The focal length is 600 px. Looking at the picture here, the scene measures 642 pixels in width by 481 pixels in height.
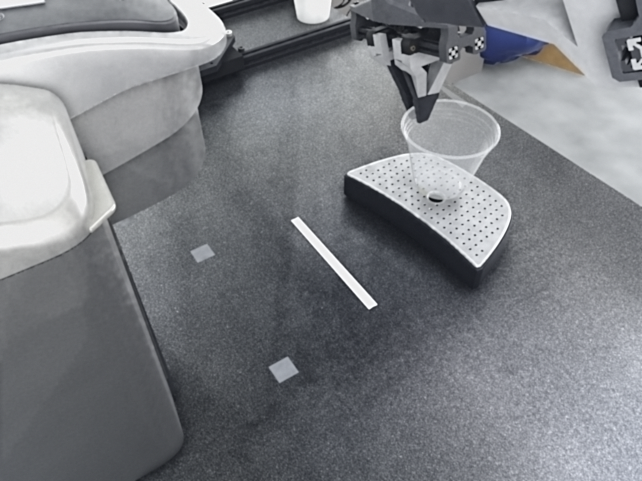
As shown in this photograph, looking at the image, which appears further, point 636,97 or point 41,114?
point 636,97

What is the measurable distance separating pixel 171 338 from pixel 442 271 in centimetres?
27.8

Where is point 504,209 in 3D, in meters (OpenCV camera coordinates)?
(0.194, -0.033, 0.631)

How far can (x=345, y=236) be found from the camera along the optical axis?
25.72 inches

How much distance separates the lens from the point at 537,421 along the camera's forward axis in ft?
1.64

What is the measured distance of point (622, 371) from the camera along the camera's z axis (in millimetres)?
531

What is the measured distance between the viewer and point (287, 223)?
26.37 inches

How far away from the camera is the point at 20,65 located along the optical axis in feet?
0.95

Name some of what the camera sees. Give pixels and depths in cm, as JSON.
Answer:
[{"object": "clear plastic cup", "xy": [471, 130], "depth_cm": 62.8}]

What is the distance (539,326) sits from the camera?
1.857 feet

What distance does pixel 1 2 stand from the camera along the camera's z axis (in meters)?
0.30

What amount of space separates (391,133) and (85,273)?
550 millimetres

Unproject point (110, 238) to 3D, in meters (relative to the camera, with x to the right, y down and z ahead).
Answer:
(-0.119, -0.001, 0.339)

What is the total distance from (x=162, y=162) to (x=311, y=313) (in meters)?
0.25

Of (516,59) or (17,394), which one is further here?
(516,59)

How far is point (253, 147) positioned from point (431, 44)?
304 millimetres

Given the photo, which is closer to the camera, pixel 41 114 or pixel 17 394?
pixel 41 114

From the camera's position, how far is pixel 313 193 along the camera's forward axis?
70.3 centimetres
